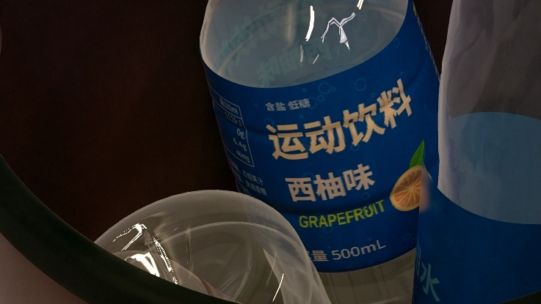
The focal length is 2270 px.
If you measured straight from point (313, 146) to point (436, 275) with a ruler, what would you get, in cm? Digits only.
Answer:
4.8
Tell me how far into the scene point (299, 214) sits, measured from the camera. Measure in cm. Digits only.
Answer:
63.3
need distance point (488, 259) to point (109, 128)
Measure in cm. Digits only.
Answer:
12.8
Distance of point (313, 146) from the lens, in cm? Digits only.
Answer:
61.4
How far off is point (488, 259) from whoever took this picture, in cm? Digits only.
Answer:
59.7
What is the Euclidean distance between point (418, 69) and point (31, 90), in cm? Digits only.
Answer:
10.5
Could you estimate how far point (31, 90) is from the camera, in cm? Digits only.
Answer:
61.8
